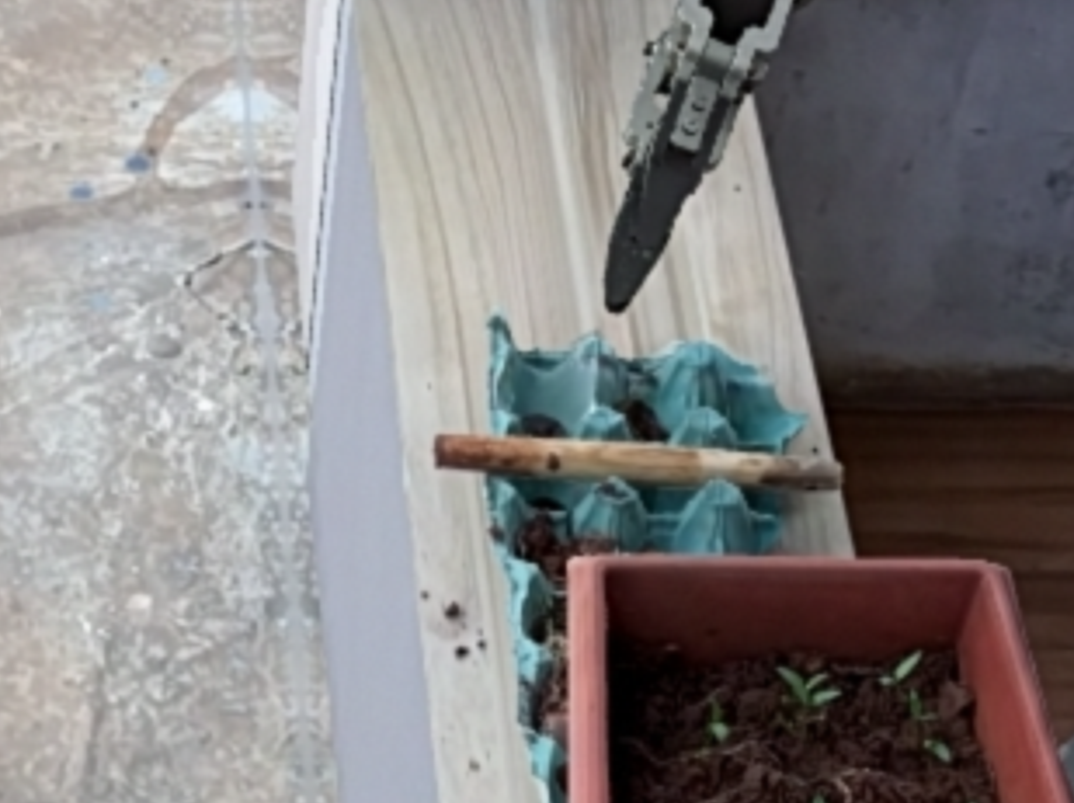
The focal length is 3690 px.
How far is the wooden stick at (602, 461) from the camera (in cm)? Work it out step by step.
Physical span ≈ 19.4 cm
Endpoints: (431, 449), (840, 480)
Apparent span = √((840 - 431)² + (480 - 449)²) = 410 px
Distance from the camera = focal length · physical span / apparent span = 3690 · 19.4 / 410 = 174.6 cm
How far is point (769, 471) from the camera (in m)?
1.726
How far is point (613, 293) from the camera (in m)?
1.313
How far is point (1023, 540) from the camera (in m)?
2.483
